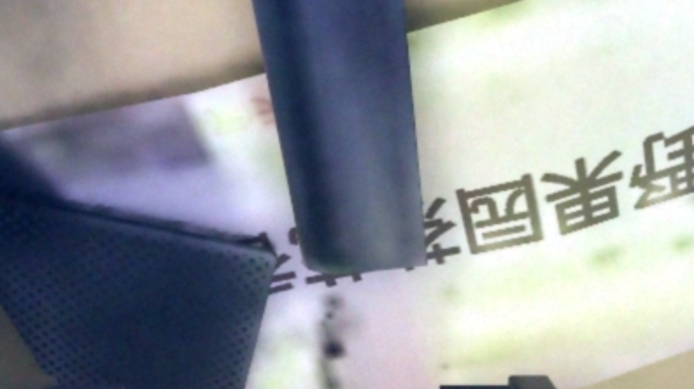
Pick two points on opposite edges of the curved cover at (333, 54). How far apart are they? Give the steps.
Real size ≈ 2.2 cm
Opposite edges: (263, 62), (408, 46)
Apparent size = sqrt((408 - 263)^2 + (62 - 46)^2) = 146 px
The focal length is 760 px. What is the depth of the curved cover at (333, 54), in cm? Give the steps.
Distance = focal length * real size / apparent size = 760 * 2.2 / 146 = 11.5 cm
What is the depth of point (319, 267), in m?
0.134
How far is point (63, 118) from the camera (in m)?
0.127
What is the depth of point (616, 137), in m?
0.128
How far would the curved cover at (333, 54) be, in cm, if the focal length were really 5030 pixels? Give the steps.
Distance = focal length * real size / apparent size = 5030 * 2.2 / 146 = 75.8 cm
